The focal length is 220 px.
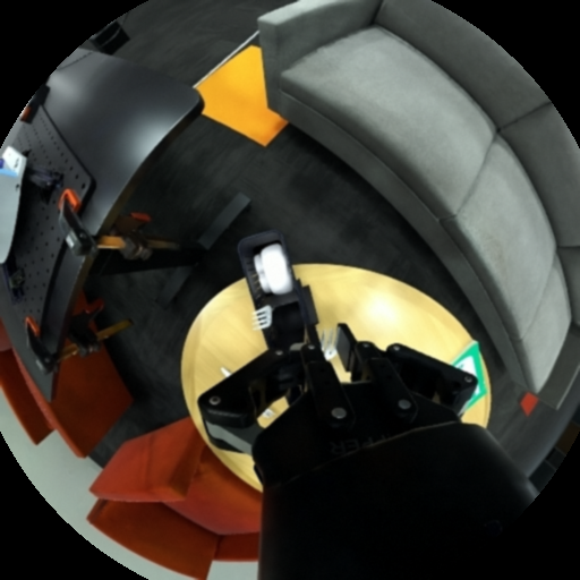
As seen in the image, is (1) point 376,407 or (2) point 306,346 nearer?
(1) point 376,407

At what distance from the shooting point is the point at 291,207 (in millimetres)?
903

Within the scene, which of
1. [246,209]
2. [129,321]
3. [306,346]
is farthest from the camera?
[246,209]

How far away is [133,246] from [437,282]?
120.2 centimetres

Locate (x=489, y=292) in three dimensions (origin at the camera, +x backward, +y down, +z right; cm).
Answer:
(-60.6, 1.1, 76.4)

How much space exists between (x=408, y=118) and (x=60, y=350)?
0.97 m

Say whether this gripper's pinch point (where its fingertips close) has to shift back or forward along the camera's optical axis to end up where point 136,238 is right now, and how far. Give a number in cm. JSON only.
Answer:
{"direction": "forward", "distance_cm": 7.3}

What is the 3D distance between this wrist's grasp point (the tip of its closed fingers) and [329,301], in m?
0.24

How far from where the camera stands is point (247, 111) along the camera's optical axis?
829 mm

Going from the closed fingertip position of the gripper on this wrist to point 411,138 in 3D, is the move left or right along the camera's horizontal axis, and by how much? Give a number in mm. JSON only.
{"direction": "right", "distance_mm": 325}

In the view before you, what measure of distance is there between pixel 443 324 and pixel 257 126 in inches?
42.33

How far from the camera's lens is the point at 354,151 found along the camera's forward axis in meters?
0.62

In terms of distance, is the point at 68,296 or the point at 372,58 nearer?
the point at 68,296

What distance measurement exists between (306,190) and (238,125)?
1.583ft

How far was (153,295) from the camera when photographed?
0.94 m

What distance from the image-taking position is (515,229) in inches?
19.62

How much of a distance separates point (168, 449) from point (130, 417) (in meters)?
0.74

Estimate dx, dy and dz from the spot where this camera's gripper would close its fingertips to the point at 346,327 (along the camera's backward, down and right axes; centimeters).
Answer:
(1.4, -0.8, 1.3)

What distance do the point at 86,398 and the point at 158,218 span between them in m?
0.87

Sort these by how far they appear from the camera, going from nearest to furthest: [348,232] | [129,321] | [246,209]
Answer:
[129,321] → [246,209] → [348,232]

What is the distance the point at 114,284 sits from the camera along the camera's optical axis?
3.032 feet

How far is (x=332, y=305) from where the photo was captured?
0.40m

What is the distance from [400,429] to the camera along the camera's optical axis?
61 mm

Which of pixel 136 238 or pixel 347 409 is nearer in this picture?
pixel 347 409

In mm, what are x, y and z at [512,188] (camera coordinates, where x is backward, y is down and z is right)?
(-478, -391, 858)

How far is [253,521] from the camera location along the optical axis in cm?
65.7

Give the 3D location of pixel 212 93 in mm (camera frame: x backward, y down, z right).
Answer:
(-801, -1045, -413)
